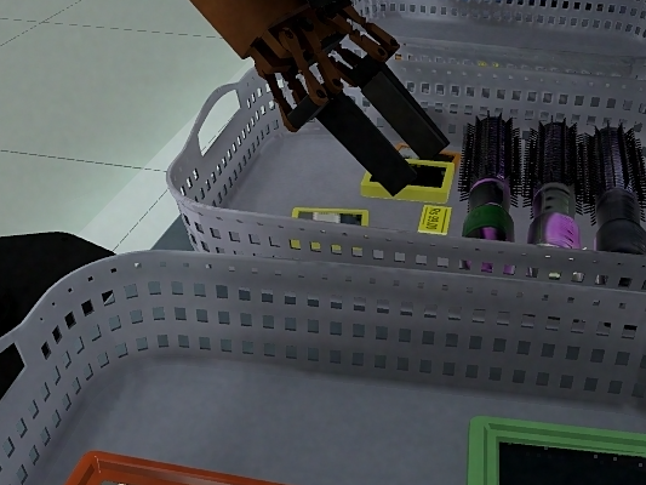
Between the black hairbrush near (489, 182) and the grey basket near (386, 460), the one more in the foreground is the grey basket.
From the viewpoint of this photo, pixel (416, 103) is 21.1in away.
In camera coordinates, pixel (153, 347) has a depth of 18.3in.
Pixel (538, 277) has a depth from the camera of 18.3in.
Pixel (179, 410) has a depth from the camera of 17.4in.
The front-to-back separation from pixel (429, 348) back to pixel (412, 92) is 9.7in.
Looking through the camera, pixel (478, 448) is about 15.8in away.
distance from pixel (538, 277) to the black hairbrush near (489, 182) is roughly 5.2in
